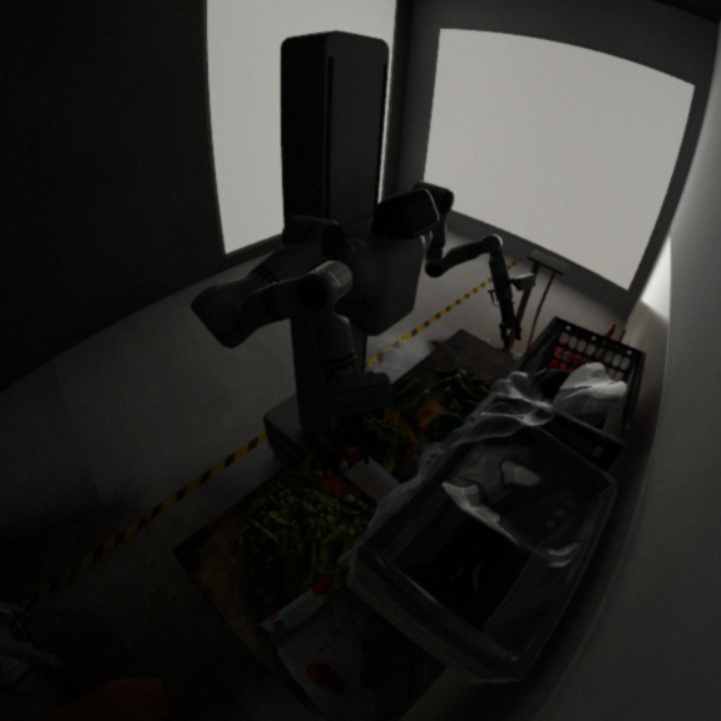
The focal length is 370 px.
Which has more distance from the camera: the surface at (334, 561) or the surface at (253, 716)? the surface at (253, 716)
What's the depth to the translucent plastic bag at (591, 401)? Depth: 77.5 centimetres.
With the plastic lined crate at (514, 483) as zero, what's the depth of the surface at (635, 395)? 13.4 centimetres farther.
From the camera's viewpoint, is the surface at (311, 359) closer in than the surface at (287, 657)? no
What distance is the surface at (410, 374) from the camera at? Approximately 118.3 centimetres.
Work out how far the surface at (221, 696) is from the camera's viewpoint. Roughly 90.1 centimetres.
